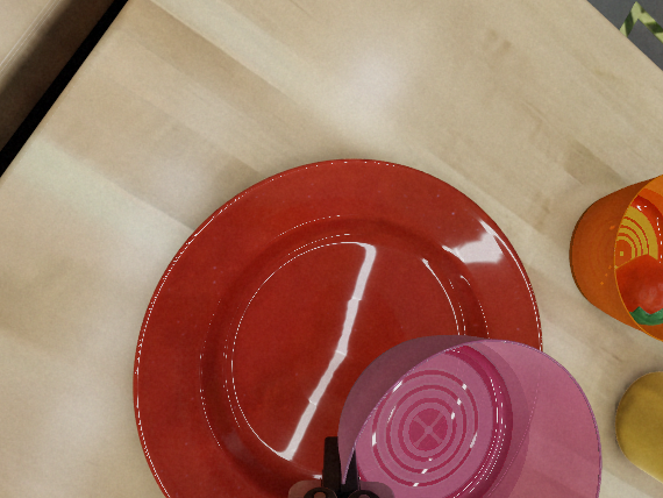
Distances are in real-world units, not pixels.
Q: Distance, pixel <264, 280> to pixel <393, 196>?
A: About 98 mm
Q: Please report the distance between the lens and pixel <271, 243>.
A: About 224 mm
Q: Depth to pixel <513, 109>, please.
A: About 273 mm
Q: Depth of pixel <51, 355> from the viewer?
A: About 216 mm
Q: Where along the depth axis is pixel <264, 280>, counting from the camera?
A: About 236 mm
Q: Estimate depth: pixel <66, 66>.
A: About 266 mm
